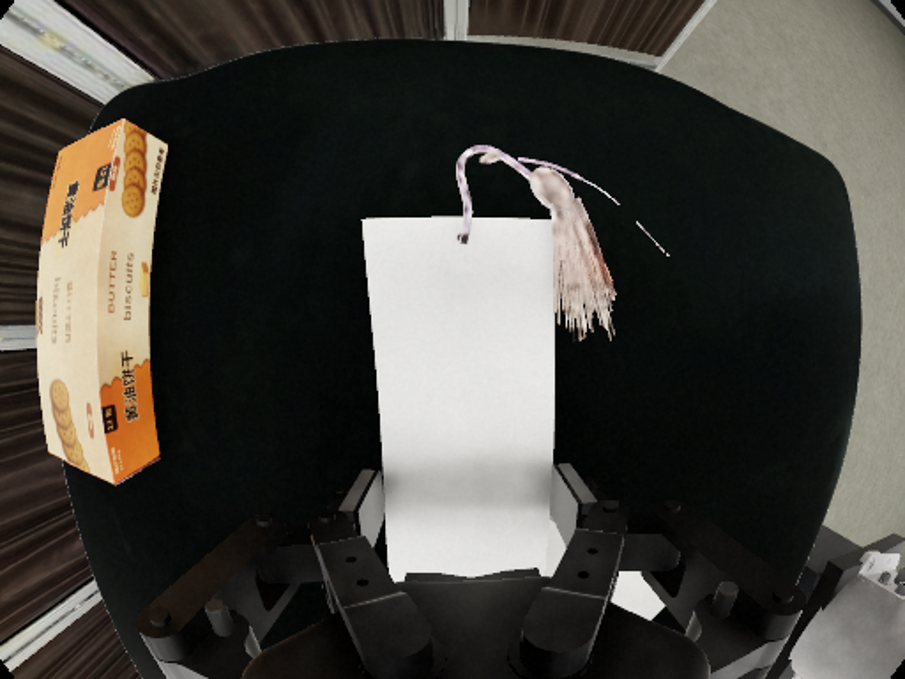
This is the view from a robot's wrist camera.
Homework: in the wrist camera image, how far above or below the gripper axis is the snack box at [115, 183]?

Just 15.4 centimeters up.

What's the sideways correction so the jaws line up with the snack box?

21.0 centimeters left.

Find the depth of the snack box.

About 15.3 centimeters.

